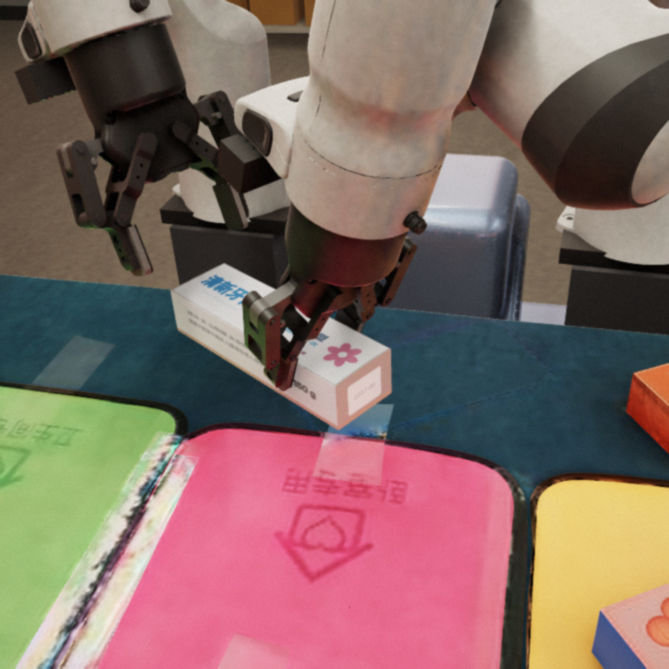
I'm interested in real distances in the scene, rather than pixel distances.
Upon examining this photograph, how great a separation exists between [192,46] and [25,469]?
506mm

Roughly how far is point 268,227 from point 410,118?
0.641m

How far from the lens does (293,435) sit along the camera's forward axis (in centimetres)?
73.9

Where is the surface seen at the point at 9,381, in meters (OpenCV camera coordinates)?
(-0.318, 0.046, 0.829)

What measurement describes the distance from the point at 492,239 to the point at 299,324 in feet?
1.644

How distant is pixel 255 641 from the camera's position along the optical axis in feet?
1.870

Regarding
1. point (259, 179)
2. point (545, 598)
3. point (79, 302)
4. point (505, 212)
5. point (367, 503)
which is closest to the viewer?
point (259, 179)

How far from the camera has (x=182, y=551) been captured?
0.637m

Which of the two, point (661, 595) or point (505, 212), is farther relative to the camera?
point (505, 212)

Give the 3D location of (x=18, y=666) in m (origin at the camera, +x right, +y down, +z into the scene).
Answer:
(-0.209, 0.220, 0.562)

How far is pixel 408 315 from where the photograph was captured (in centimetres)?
89.0

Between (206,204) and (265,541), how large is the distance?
534 millimetres

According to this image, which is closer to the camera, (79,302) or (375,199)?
(375,199)

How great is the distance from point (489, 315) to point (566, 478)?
41.8 cm

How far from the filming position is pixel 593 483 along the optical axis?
26.60 inches

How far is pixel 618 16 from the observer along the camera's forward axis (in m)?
0.405

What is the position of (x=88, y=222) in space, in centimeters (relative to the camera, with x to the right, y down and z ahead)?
(-17.0, -7.7, 58.6)

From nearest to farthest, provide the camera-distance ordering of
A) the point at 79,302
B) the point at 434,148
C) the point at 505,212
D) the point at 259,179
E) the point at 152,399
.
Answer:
the point at 434,148, the point at 259,179, the point at 152,399, the point at 79,302, the point at 505,212

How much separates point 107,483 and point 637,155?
494 mm

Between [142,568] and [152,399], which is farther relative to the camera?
[152,399]

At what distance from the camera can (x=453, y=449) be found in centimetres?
72.0

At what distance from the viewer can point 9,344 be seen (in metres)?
0.881

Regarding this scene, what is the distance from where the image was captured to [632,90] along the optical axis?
1.267ft
